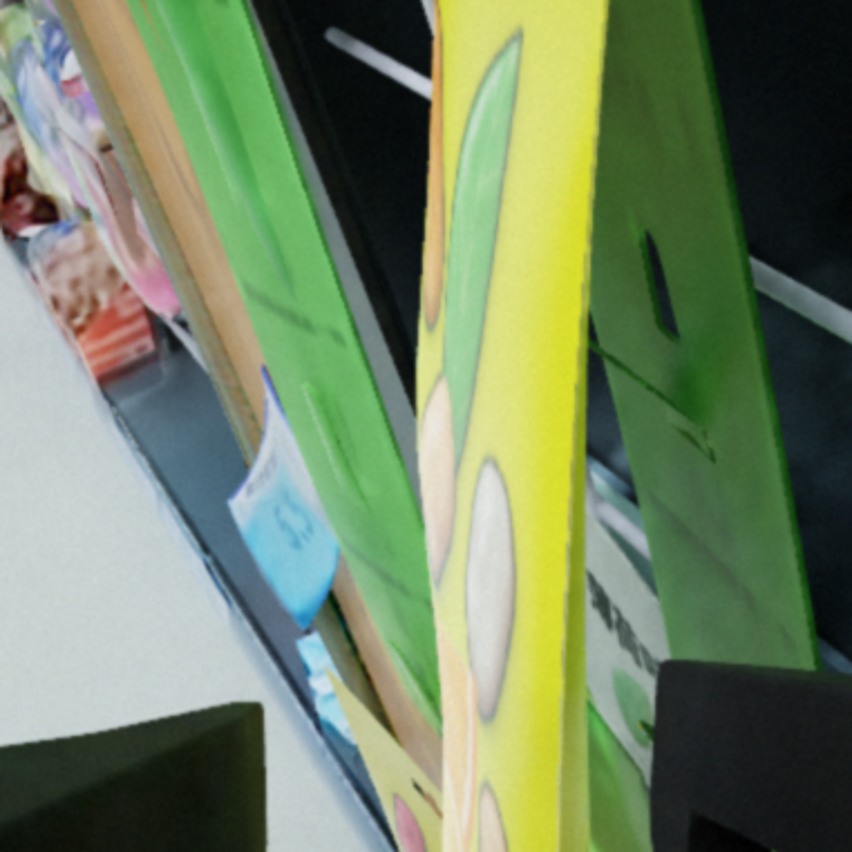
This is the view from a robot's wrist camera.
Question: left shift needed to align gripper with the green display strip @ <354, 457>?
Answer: Yes.

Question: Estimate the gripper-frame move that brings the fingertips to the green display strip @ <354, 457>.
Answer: 1.1 centimetres to the left; 2.7 centimetres down; 18.0 centimetres forward.

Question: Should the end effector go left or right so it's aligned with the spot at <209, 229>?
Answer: Left.

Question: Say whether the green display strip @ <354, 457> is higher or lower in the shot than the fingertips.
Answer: Higher.

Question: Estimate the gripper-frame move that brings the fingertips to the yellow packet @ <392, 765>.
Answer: 0.3 centimetres to the left; 11.5 centimetres down; 22.9 centimetres forward.

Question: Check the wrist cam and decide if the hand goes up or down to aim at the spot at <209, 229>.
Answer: Up.

